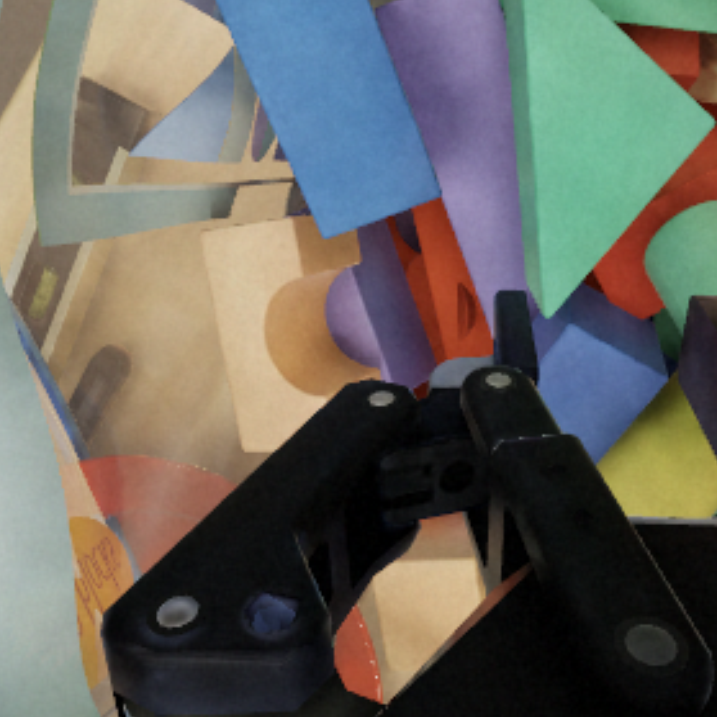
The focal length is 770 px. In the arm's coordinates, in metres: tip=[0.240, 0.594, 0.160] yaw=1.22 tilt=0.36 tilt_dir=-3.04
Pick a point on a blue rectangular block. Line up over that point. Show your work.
Blue rectangular block: pixel (350, 134)
Where the gripper would land: (598, 283)
Gap right in the image ≈ -0.068 m
Gap up in the image ≈ 0.044 m
Image right, in the arm's axes = (cos(yaw), sin(yaw)) = (cos(1.22), sin(1.22)) = (0.344, 0.939)
Image up, in the arm's axes = (-sin(yaw), cos(yaw)) = (-0.939, 0.344)
Move = gap right × image right + gap up × image up = -0.068 × (0.344, 0.939) + 0.044 × (-0.939, 0.344) = (-0.065, -0.049) m
New position = tip + move = (0.240, 0.594) + (-0.065, -0.049) = (0.175, 0.545) m
Distance to move = √((-0.065)² + (-0.049)²) = 0.081 m
Lined up already (within 0.02 m)? 0.081 ≥ 0.02, so no
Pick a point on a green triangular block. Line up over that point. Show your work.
Green triangular block: pixel (597, 83)
Where the gripper would land: (598, 283)
Gap right in the image ≈ -0.003 m
Gap up in the image ≈ 0.060 m
Image right, in the arm's axes = (cos(yaw), sin(yaw)) = (cos(1.22), sin(1.22)) = (0.344, 0.939)
Image up, in the arm's axes = (-sin(yaw), cos(yaw)) = (-0.939, 0.344)
Move = gap right × image right + gap up × image up = -0.003 × (0.344, 0.939) + 0.060 × (-0.939, 0.344) = (-0.057, 0.018) m
New position = tip + move = (0.240, 0.594) + (-0.057, 0.018) = (0.183, 0.612) m
Distance to move = √((-0.057)² + 0.018²) = 0.060 m
Lined up already (within 0.02 m)? 0.060 ≥ 0.02, so no
